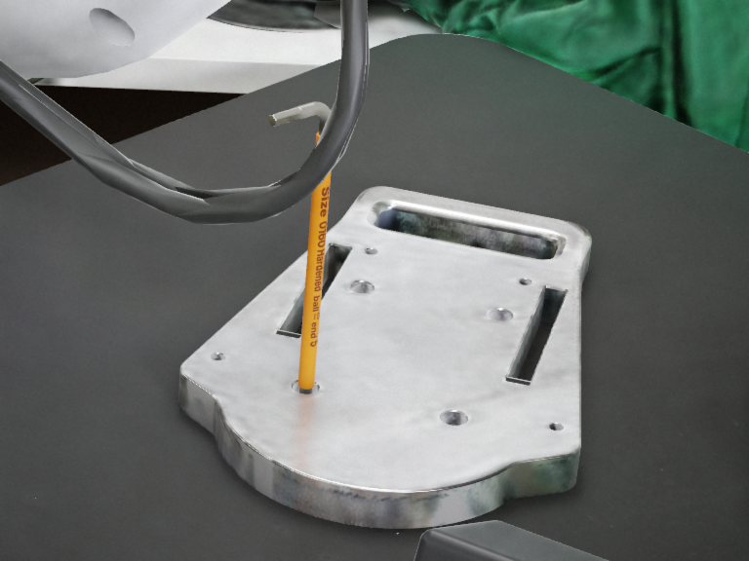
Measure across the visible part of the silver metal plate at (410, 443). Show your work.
Real span ≈ 18.1 cm
Opposite edges: (199, 347), (581, 367)
Apparent span = sqrt((581 - 199)^2 + (367 - 347)^2) = 383 px
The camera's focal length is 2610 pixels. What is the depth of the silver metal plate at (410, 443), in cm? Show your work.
Depth = focal length * real span / apparent span = 2610 * 18.1 / 383 = 123.3 cm
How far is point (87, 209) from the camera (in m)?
1.378
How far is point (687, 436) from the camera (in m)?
1.231
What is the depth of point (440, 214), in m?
1.365
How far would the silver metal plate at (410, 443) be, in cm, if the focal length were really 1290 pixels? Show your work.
Depth = focal length * real span / apparent span = 1290 * 18.1 / 383 = 61.0 cm
